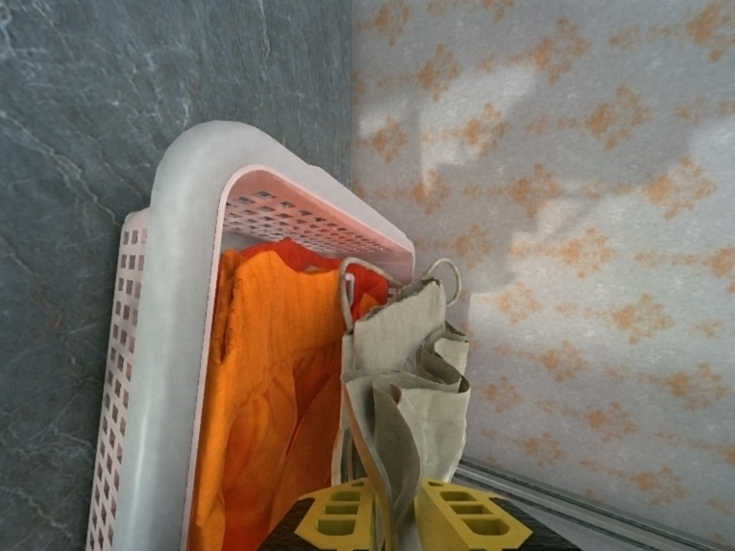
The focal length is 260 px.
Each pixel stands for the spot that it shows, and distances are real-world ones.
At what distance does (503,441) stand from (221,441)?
17.80 inches

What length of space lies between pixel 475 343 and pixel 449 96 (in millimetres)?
333

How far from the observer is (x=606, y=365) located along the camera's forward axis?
32.0 centimetres

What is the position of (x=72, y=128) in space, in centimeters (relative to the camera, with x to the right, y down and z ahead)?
(-12.9, -6.5, 11.3)

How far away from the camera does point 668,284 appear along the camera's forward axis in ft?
0.927

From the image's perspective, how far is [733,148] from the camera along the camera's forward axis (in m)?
0.244

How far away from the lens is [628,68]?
259mm

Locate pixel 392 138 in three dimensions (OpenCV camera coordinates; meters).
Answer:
(0.035, -0.192, 0.362)

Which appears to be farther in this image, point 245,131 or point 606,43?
point 606,43

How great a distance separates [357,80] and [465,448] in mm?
587

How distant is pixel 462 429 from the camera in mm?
163

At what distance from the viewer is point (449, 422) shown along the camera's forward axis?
15.6 cm

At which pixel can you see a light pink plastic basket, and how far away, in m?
(157,413), 0.061 m

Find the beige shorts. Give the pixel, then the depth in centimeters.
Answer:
(384, 355), 14.2 centimeters

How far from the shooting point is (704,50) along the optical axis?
238mm

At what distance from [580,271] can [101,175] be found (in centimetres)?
42.8

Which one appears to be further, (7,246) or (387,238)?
(387,238)

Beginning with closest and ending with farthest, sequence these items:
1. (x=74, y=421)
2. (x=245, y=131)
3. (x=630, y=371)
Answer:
1. (x=245, y=131)
2. (x=74, y=421)
3. (x=630, y=371)

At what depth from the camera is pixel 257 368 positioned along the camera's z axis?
0.095 m
